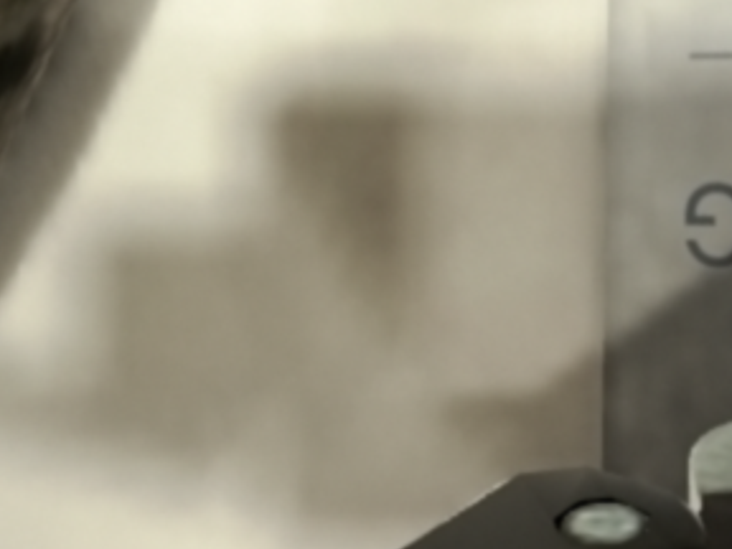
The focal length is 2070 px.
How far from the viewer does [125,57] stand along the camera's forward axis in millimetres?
185

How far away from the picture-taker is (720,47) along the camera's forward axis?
0.560 feet

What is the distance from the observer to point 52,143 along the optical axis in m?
0.188

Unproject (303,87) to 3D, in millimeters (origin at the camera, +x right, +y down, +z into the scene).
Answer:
(-5, -16, 182)

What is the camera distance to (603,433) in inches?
7.02

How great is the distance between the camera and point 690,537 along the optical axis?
11.6 centimetres

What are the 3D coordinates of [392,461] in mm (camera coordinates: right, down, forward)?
(2, 17, 185)

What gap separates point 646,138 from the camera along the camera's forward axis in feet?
0.569

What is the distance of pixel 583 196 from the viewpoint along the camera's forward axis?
17.7 cm

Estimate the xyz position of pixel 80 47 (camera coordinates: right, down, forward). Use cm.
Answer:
(-2.5, -2.0, 18.6)

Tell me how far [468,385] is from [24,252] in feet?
0.139

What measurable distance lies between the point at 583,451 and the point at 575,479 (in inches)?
2.30

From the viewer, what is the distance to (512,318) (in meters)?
0.180

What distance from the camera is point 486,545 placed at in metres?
0.116
